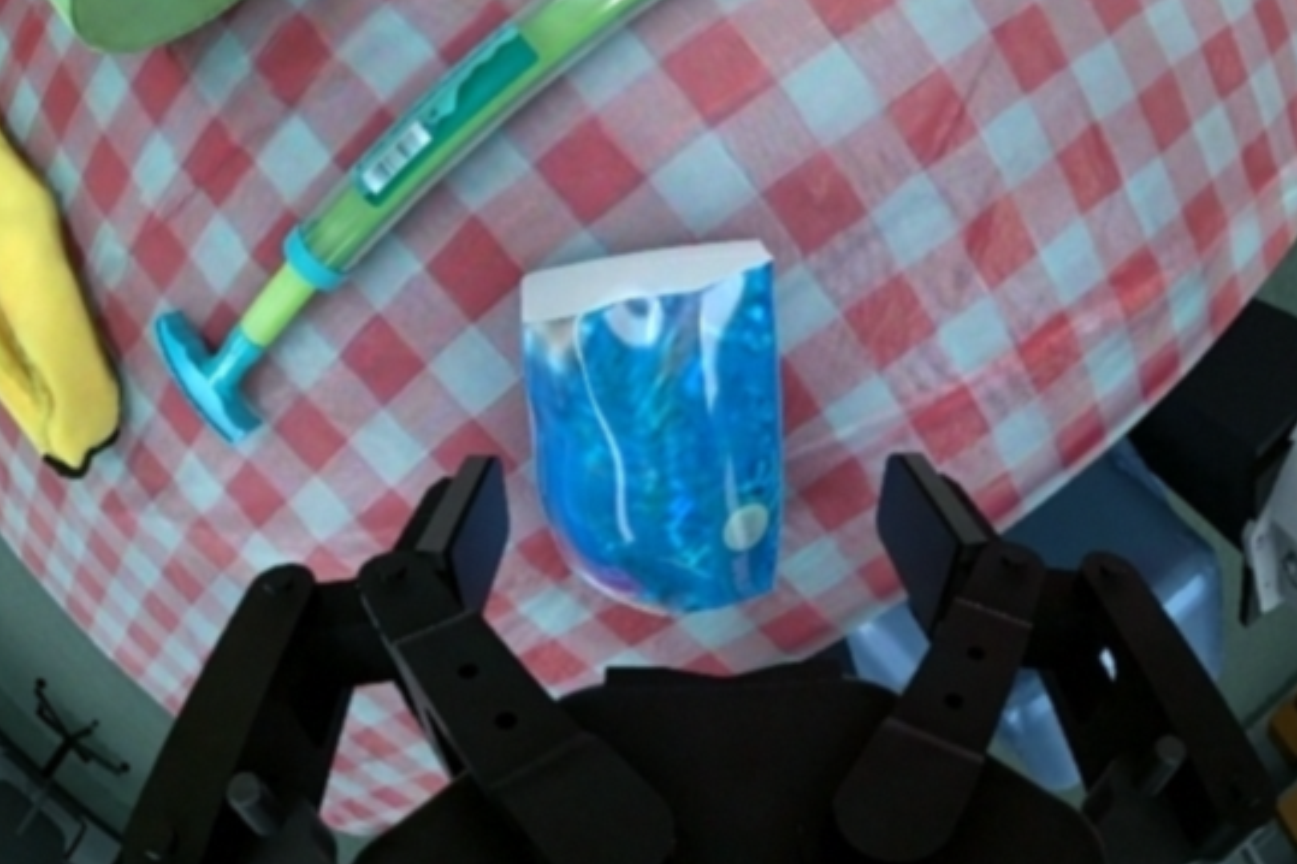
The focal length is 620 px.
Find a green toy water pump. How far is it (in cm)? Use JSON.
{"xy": [383, 169], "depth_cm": 19.4}
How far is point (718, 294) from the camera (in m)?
0.18
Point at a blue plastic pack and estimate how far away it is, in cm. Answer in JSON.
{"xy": [624, 350], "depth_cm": 18.4}
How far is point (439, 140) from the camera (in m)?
0.19
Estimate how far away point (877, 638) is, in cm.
78.5
